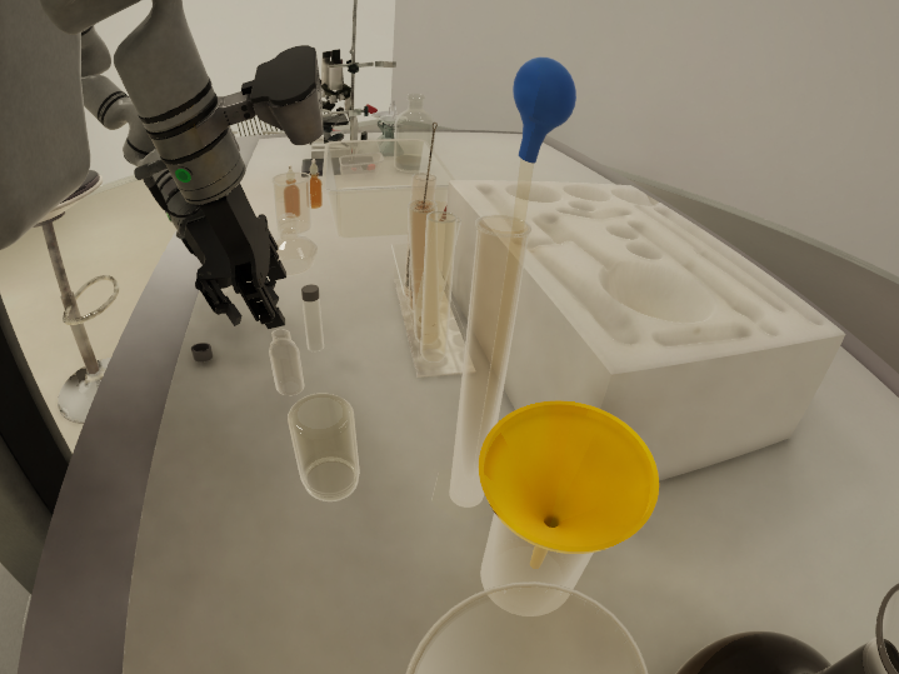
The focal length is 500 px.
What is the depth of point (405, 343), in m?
0.615
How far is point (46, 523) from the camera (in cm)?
49.1
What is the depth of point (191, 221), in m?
0.566
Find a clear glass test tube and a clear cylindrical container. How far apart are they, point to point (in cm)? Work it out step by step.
Clear glass test tube: at (440, 299), depth ≈ 52.3 cm
Clear cylindrical container: at (325, 458), depth ≈ 37.3 cm
Difference in the image plane ≈ 15.8 cm
Depth difference = 52.3 - 37.3 = 15.0 cm
Distance = sqrt(difference in the image plane^2 + depth difference^2) = sqrt(15.8^2 + 15.0^2) = 21.8 cm
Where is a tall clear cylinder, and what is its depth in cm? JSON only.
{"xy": [499, 321], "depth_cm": 30.8}
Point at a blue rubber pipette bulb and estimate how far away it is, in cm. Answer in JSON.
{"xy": [543, 111], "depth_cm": 23.2}
